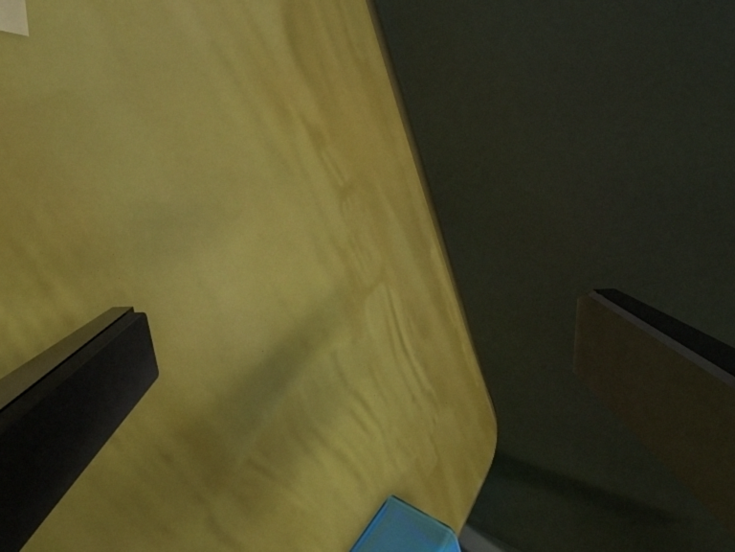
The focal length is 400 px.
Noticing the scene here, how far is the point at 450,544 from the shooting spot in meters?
0.200

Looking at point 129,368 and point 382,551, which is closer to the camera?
point 129,368

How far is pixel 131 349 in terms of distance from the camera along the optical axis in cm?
6.8

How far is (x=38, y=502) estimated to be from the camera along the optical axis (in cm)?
4.6

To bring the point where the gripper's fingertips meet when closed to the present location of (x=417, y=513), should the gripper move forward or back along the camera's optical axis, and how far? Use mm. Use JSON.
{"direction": "forward", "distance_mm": 138}

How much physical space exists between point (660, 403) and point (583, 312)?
2.1cm

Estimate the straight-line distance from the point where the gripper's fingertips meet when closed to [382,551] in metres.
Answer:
0.176

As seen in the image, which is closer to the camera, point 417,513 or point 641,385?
point 641,385

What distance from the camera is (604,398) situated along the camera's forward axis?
2.79 inches

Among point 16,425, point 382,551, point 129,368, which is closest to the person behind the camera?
point 16,425

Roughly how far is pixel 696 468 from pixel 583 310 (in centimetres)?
2.9

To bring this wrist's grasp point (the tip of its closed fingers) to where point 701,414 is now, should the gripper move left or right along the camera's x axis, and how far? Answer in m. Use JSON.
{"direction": "right", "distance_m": 0.042}

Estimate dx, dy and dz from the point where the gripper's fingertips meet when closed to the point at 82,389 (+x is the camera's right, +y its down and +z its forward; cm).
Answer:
(-3.9, 0.5, -2.3)

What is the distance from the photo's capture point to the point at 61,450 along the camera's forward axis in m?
0.050

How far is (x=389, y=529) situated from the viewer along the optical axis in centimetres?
21.1

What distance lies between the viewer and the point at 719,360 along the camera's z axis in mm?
54

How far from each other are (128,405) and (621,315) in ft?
0.268

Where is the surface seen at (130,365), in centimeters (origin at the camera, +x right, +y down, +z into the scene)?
(-4.2, 1.6, 6.7)

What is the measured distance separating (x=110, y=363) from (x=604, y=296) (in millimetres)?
84

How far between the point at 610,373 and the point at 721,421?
0.78 inches

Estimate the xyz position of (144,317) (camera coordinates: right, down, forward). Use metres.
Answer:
(-0.042, 0.008, 0.072)

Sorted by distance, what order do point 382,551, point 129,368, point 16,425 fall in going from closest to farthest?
point 16,425
point 129,368
point 382,551

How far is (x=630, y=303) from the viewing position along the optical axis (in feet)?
0.234

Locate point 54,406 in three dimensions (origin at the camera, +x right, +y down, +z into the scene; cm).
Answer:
(-4.1, 1.7, 4.9)

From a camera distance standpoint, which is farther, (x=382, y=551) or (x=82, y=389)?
(x=382, y=551)

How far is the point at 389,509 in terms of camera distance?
22.0 cm
